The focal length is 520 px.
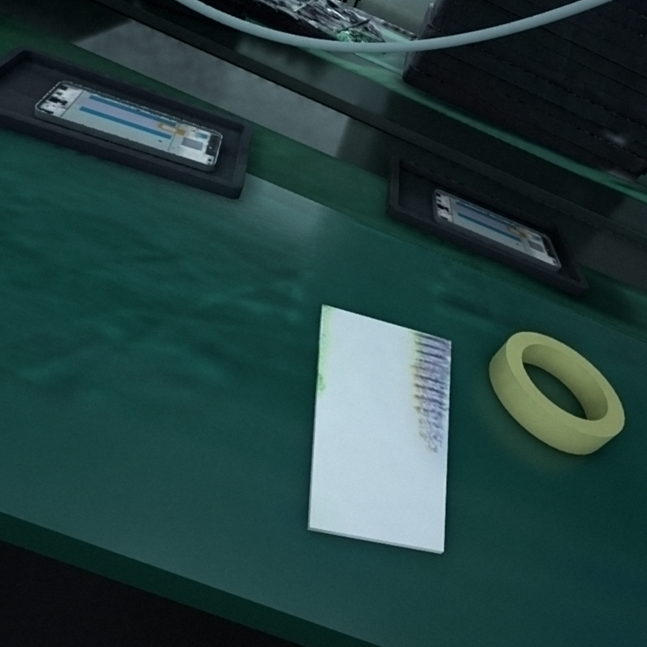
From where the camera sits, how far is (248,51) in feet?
2.621

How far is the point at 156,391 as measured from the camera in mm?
302

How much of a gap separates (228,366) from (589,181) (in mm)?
908

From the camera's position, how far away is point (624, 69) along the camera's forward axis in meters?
0.942

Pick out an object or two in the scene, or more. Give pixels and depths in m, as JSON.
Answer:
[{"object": "white card", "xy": [365, 389], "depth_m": 0.363}]

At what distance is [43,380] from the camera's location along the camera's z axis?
0.916 ft

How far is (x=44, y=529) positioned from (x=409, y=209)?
47.6 cm

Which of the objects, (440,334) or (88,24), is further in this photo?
(88,24)

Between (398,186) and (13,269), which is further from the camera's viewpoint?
(398,186)

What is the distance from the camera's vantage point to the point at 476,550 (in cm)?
31.1

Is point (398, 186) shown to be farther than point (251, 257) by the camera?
Yes

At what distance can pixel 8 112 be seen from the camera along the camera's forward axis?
41.4 cm

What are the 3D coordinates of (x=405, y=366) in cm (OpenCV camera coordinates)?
(6.2, 3.1, 39.6)

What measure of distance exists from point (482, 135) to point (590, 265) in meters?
0.373

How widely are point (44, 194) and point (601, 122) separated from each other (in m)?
1.014

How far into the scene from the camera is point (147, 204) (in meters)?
0.422

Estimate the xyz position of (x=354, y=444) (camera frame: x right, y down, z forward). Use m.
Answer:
(0.019, 0.073, 0.326)

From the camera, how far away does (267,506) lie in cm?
27.9
